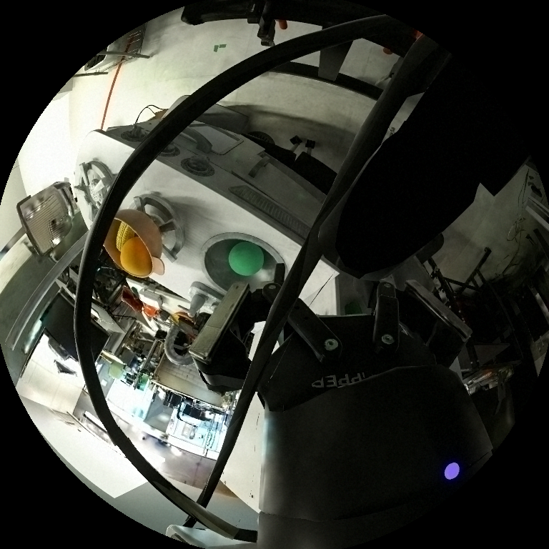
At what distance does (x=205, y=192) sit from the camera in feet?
0.800

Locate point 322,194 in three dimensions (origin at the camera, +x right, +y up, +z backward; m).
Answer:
(0.152, 0.257, -0.575)

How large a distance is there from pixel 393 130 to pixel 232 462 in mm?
1384

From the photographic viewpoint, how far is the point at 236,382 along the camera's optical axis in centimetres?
7.2

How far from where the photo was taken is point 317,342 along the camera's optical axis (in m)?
0.072

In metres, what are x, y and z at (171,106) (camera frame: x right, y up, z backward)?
(-0.267, 0.437, -0.323)

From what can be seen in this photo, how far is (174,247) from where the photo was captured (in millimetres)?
313

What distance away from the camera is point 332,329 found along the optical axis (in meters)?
0.086

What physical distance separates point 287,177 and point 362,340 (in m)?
0.469

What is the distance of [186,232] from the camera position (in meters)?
0.300

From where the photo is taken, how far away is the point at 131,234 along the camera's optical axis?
246 mm

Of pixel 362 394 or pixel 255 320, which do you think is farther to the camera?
pixel 255 320

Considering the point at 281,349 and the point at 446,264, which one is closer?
the point at 281,349

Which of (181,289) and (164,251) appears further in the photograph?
(181,289)

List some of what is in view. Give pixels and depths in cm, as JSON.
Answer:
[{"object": "green toy ball", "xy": [245, 256], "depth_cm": 32.4}, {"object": "tap spout", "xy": [181, 359], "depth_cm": 31.1}]

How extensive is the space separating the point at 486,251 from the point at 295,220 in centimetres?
179.2

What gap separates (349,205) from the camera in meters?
0.020

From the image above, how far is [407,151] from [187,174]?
11.21 inches
